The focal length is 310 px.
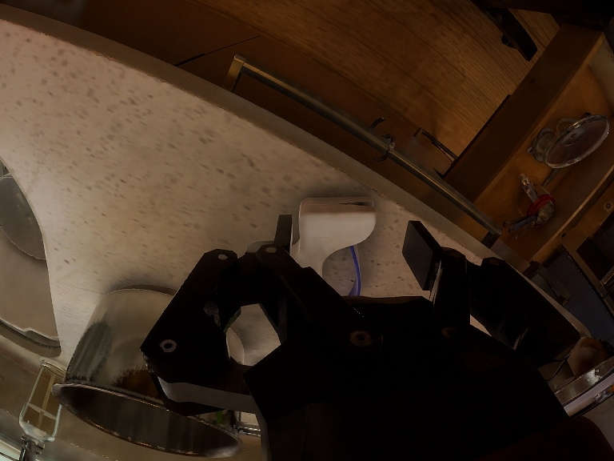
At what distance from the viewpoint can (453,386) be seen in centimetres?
4.2

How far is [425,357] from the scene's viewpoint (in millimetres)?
75

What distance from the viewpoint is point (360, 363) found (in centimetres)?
7.0

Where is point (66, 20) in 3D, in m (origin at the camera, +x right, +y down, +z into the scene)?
(-0.221, -0.193, 0.178)

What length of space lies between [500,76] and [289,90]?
45.45 inches

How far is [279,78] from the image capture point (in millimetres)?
212

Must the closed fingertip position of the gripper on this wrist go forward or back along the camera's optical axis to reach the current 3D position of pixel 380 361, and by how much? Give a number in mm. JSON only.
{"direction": "back", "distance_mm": 99}

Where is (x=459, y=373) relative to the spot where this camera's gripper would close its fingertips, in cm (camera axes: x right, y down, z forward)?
(1.6, 3.7, -10.5)

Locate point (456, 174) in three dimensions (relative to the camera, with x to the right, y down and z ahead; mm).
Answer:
(275, -103, 523)

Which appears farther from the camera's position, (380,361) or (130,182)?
(130,182)

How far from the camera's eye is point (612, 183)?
1.12m

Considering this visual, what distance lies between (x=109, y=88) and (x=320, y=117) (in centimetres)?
23.2

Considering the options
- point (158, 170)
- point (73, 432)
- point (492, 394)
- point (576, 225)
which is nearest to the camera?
point (492, 394)

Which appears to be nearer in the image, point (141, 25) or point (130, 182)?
point (130, 182)

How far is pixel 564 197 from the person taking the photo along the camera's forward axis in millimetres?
513

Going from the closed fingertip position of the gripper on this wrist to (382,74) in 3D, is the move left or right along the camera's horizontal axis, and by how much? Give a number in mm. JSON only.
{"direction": "right", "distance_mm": 237}

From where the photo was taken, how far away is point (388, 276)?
23.8 cm

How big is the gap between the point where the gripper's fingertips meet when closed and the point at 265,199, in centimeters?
5.6

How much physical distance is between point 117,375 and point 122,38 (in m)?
0.27

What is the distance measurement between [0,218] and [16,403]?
0.35m

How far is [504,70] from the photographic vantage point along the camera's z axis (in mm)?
920

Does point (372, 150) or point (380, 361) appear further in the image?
point (372, 150)

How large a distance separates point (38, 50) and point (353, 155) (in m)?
0.27

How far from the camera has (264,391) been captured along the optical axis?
0.07 metres

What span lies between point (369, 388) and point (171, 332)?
0.176 feet

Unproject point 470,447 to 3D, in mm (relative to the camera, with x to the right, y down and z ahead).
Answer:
(22, 30, 31)

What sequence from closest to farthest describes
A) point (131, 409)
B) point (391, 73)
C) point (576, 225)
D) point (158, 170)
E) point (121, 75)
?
1. point (121, 75)
2. point (158, 170)
3. point (131, 409)
4. point (391, 73)
5. point (576, 225)
